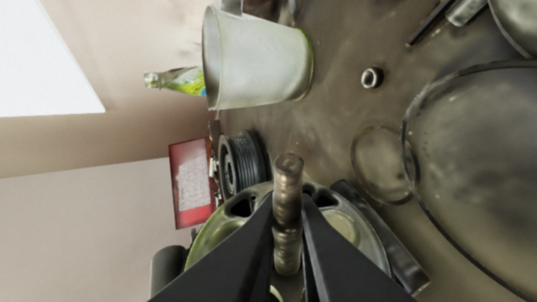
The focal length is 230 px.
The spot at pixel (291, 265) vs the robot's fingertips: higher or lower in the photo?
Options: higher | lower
lower
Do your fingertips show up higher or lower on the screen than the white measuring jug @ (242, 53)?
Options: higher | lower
lower
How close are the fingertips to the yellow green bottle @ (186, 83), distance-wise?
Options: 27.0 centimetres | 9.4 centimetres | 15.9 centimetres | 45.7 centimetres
27.0 centimetres
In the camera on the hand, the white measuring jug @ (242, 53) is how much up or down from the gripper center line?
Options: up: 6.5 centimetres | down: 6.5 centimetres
up: 6.5 centimetres
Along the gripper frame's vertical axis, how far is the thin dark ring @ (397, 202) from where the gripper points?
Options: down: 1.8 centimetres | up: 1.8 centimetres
down: 1.8 centimetres
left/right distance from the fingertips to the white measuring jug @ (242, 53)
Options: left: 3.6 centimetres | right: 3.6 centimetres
left: 3.6 centimetres
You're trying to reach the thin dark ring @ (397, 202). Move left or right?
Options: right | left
right
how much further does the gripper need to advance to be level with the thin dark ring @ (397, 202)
2.2 centimetres
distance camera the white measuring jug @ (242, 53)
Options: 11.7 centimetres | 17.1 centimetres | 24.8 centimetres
17.1 centimetres
